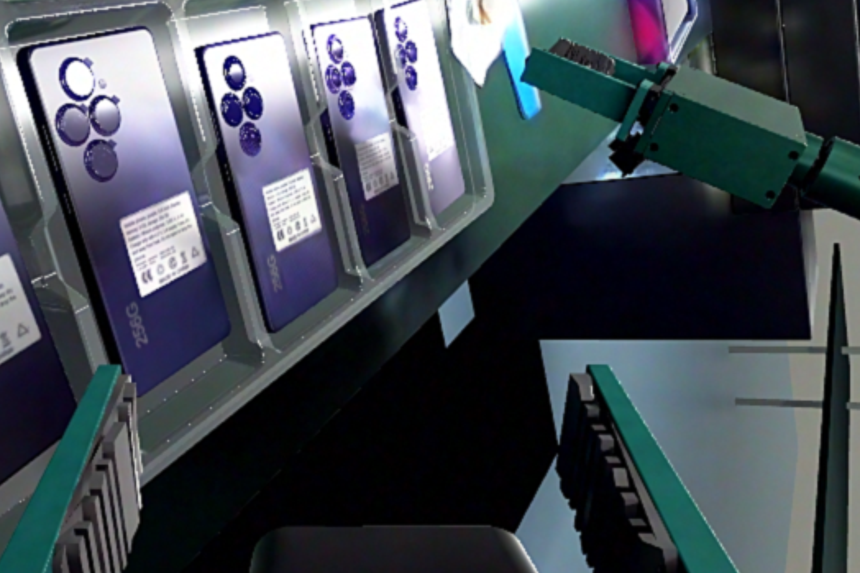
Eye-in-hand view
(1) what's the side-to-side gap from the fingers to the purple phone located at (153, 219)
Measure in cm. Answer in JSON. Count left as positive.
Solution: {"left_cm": 8.7}
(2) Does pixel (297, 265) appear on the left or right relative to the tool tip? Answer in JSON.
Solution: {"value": "left"}
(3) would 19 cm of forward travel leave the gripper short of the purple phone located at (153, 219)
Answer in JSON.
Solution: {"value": true}
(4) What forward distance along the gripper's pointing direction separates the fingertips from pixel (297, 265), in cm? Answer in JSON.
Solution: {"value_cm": 31.7}
